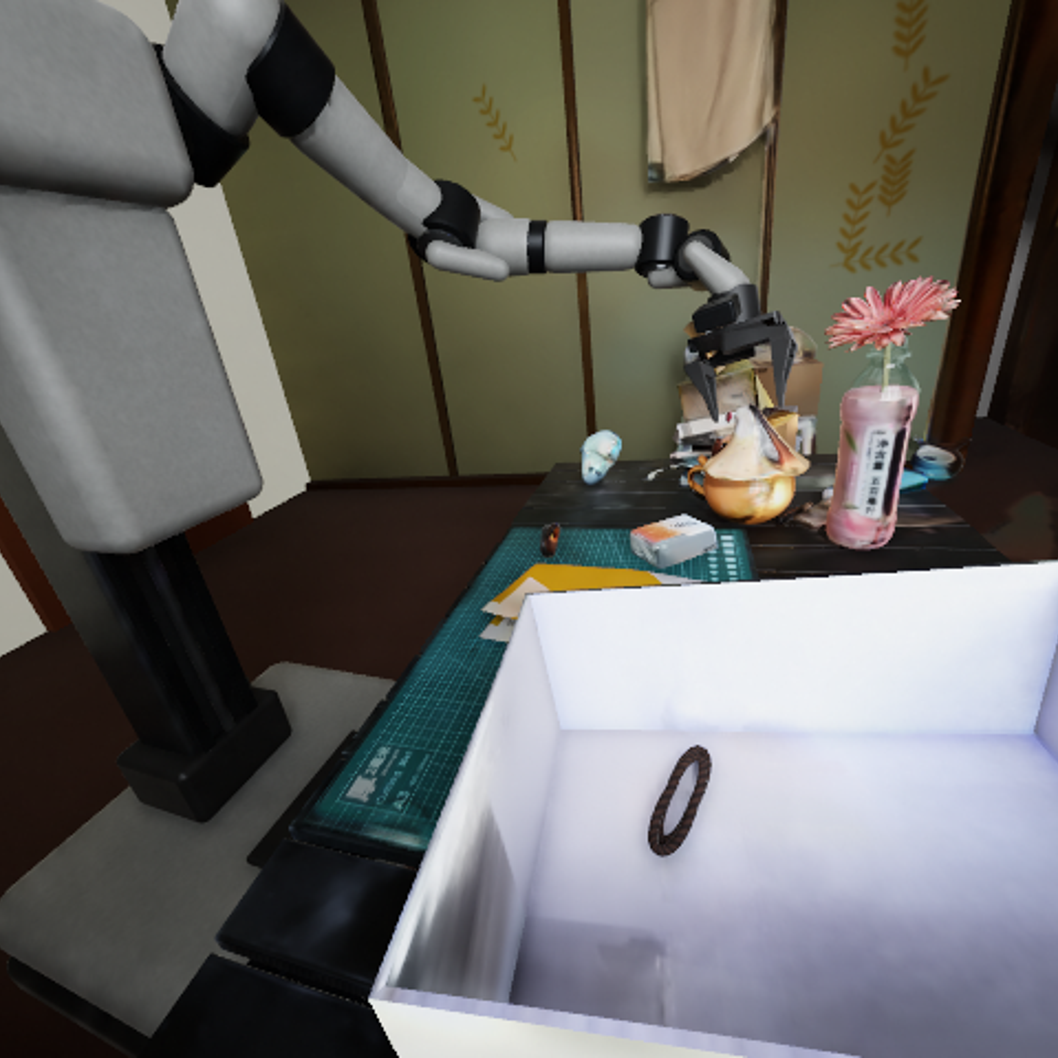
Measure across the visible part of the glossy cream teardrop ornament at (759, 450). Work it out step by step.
Real size: about 7.4 cm
Opposite edges: (730, 480), (777, 434)
Size in the image = sqrt((777 - 730)^2 + (480 - 434)^2) = 66 px
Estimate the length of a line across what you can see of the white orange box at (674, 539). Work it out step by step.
Real size: about 8.7 cm
Opposite edges: (634, 553), (711, 527)
Size in the image = sqrt((711 - 634)^2 + (553 - 527)^2) = 81 px
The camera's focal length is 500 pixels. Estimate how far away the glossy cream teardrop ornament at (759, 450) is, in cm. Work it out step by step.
Distance = focal length * real size / size in the image = 500 * 7.4 / 66 = 56.1 cm
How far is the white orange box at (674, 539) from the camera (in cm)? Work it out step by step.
Distance = focal length * real size / size in the image = 500 * 8.7 / 81 = 53.7 cm
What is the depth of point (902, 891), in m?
0.220
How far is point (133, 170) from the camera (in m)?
0.396
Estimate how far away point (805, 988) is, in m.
0.196
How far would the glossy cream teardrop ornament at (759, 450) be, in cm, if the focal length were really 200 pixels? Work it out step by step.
Distance = focal length * real size / size in the image = 200 * 7.4 / 66 = 22.4 cm
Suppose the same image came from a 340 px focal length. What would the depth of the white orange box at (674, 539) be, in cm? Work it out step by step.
Distance = focal length * real size / size in the image = 340 * 8.7 / 81 = 36.5 cm
